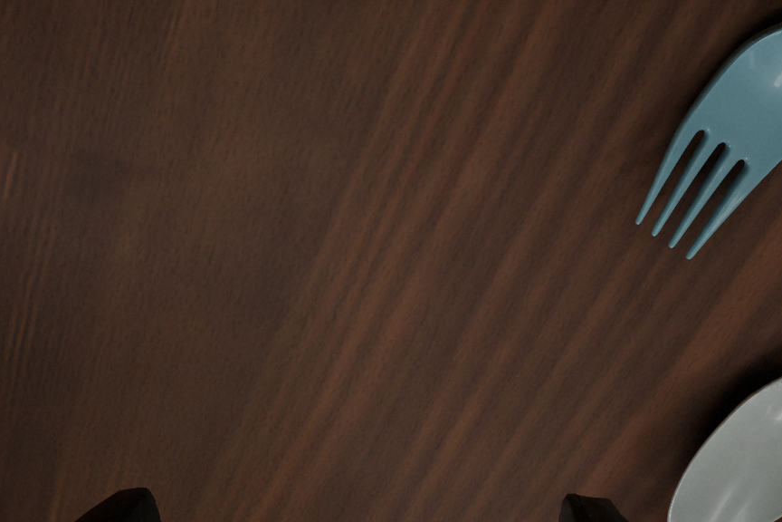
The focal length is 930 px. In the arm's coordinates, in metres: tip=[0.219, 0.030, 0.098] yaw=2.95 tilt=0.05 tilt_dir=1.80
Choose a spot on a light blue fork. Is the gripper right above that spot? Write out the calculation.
Light blue fork: at (767, 100)
Where the gripper would land: (355, 114)
Offset right in the picture ~ 0.086 m
Offset up in the picture ~ 0.004 m
Picture right, in the arm's axes = (cos(yaw), sin(yaw)) = (cos(2.95), sin(2.95)) = (-0.982, 0.190)
Picture up, in the arm's axes = (-sin(yaw), cos(yaw)) = (-0.190, -0.982)
Move = offset right * picture right + offset up * picture up = 0.086 * (-0.982, 0.190) + 0.004 * (-0.190, -0.982) = (-0.085, 0.012) m
New position = tip + move = (0.219, 0.030) + (-0.085, 0.012) = (0.134, 0.042) m
Length of the move = sqrt((-0.085)**2 + 0.012**2) = 0.086 m
Lined up (within 0.02 m)? 0.086 >= 0.02, so no
